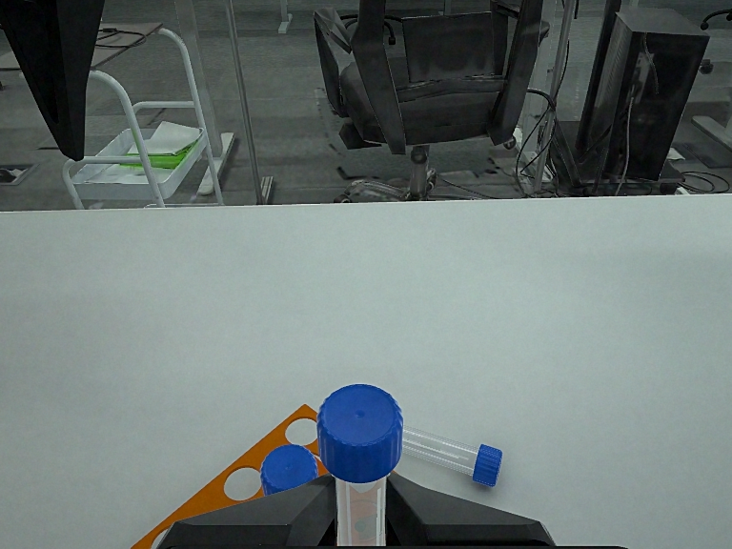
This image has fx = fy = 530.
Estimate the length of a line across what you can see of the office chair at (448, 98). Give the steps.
True size: about 54.3 cm
Endpoints: (329, 102), (524, 97)
Apparent size = sqrt((524 - 329)^2 + (102 - 97)^2) = 195 px
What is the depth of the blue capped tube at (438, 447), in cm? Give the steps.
True size: about 1.6 cm
Endpoints: (433, 463), (442, 436)
Apparent size = sqrt((442 - 433)^2 + (463 - 436)^2) = 28 px
Distance from the camera = focal length * true size / apparent size = 530 * 1.6 / 28 = 30.3 cm
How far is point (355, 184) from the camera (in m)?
1.936
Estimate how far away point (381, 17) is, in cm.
113.7
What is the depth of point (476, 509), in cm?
9.1
